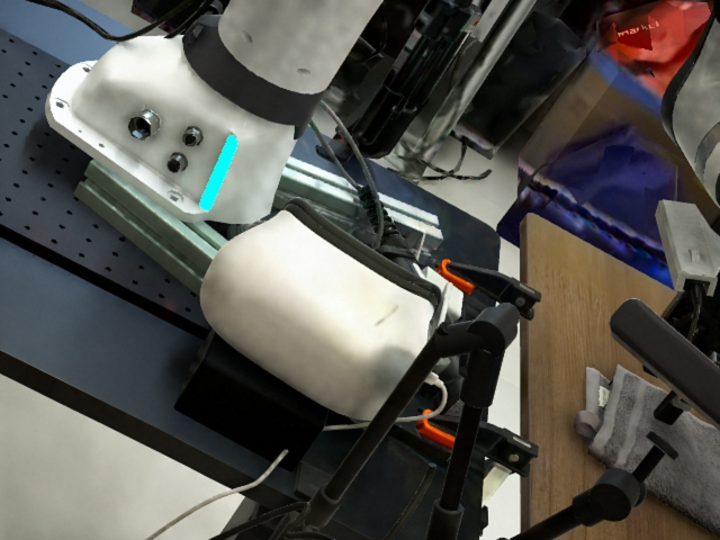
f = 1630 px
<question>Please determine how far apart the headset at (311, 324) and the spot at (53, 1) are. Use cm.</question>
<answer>Around 52cm.</answer>
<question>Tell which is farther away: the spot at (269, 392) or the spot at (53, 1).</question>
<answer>Probably the spot at (53, 1).</answer>
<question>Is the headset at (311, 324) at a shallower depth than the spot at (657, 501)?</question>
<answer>yep</answer>
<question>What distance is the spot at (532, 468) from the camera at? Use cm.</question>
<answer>Depth: 150cm.</answer>
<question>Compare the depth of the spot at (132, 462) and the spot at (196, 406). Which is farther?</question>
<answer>That would be the spot at (132, 462).</answer>
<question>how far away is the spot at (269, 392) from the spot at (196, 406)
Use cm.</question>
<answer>6cm or so.</answer>
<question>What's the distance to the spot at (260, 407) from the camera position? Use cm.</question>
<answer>It's roughly 128cm from the lens.</answer>
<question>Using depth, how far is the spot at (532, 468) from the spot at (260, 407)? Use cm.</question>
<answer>The distance is about 33cm.</answer>
